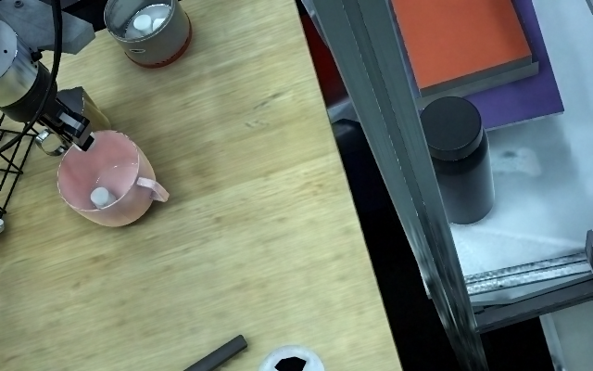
The estimated depth of the pink mug at column 137, row 182 from the camera is 47.7 in.
The camera is separated from the dark grey bar at column 232, row 348 by 45.4 in.
From the viewpoint of this photo, the point at column 504, row 31 is 45.4 in away.
The distance from the camera to the point at column 261, row 367 is 45.1 in.
Relative to the camera, the point at column 486, row 112 sits at a depth of 46.3 in.
The distance between the lens and the point at column 176, row 248 is 49.2 in.
